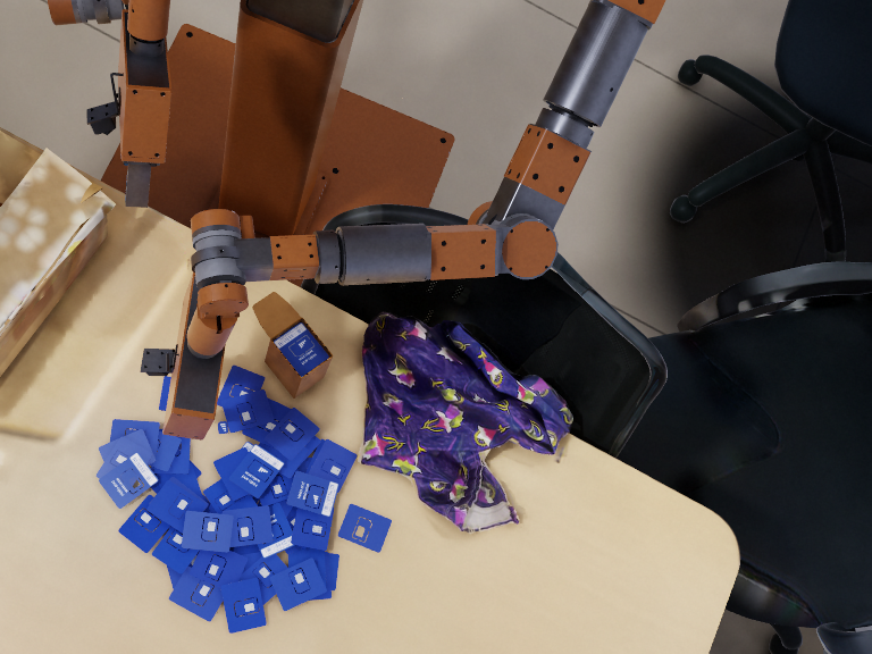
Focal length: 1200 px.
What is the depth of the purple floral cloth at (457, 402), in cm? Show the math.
True span ≈ 18.8 cm
Endpoints: (407, 478), (491, 351)
Apparent span = √((491 - 407)² + (478 - 351)²) = 152 px
Depth = focal length · true span / apparent span = 1200 · 18.8 / 152 = 148.4 cm
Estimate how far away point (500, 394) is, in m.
1.502
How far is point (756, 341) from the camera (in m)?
2.004
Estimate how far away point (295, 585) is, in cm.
140.9
